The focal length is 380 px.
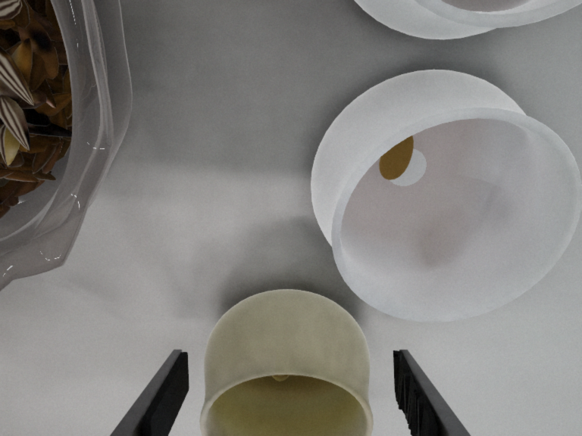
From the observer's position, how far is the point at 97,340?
20.4cm

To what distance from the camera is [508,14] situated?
0.082 meters

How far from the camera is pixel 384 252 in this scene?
0.158m

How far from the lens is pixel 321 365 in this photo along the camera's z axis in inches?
5.51

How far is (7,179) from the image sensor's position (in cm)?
14.4

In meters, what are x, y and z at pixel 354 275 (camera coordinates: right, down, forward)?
(0.020, 0.018, 0.119)

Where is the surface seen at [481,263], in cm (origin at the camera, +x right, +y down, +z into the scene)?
(6.9, 1.6, 13.7)

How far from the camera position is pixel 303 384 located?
204mm

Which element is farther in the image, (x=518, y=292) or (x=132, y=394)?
(x=132, y=394)

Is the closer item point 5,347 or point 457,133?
point 457,133

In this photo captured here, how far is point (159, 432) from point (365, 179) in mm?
123

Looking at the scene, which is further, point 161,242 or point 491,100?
point 161,242

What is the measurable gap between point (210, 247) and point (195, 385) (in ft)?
0.320

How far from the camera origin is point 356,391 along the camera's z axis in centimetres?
14.1

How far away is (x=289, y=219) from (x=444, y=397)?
0.501 feet

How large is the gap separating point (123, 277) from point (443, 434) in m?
0.150

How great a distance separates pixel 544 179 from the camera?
0.378 ft
